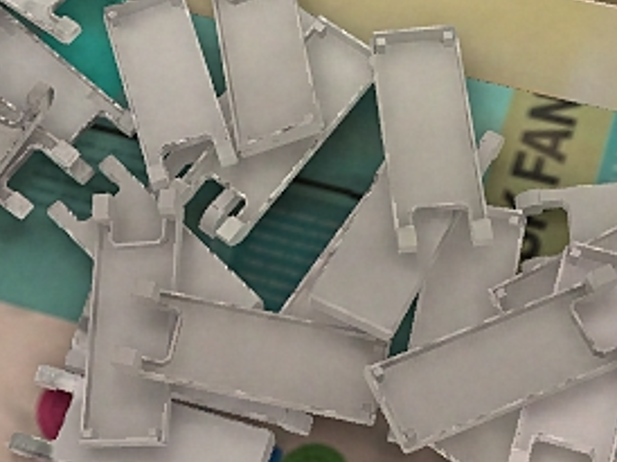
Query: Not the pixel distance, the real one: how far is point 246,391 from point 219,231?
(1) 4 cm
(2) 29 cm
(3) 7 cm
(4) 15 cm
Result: (3) 7 cm
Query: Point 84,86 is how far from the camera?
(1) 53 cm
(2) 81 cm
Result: (2) 81 cm
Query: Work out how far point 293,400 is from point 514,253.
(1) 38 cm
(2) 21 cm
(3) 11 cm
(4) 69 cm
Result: (3) 11 cm
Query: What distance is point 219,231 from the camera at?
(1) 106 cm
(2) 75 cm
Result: (2) 75 cm
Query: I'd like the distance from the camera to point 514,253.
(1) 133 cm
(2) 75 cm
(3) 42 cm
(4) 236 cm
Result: (2) 75 cm
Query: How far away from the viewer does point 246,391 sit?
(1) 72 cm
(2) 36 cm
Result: (1) 72 cm
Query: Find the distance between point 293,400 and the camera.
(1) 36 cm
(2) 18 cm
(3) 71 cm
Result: (3) 71 cm
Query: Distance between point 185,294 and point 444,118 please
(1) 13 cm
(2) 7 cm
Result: (1) 13 cm
